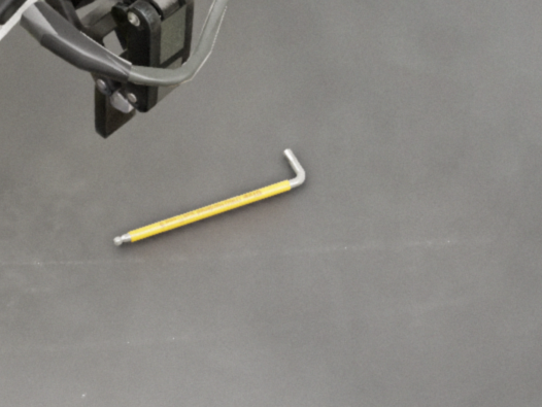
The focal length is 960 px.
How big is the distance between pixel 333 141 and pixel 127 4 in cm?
41.2

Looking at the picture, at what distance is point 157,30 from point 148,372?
1.042 ft

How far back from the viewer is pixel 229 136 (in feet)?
2.525

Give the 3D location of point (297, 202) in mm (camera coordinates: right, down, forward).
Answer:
(20, -1, 738)

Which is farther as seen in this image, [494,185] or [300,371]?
[494,185]

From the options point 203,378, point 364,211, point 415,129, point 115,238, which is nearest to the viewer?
point 203,378

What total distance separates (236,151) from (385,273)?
154 mm

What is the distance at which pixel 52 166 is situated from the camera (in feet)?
2.400

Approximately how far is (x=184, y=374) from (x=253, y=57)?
11.99 inches

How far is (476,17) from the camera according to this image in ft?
2.925

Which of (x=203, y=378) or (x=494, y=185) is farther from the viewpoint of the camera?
(x=494, y=185)

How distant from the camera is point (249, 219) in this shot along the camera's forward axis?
28.47 inches

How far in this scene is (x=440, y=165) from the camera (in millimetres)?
778

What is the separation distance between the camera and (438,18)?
0.884 metres

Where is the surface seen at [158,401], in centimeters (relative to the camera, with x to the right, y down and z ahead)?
(-7.4, 12.9, 62.8)

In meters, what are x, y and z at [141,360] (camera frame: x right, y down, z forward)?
(-0.086, 0.105, 0.644)

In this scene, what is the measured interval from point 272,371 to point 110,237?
0.509 feet

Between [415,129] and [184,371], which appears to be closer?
[184,371]

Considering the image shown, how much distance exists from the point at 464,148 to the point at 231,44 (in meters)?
0.217

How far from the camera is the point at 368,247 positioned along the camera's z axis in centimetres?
72.1

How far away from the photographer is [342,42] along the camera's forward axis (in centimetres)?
84.9

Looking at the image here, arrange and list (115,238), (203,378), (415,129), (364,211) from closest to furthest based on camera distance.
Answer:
(203,378) → (115,238) → (364,211) → (415,129)

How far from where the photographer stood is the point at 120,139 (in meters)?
0.755
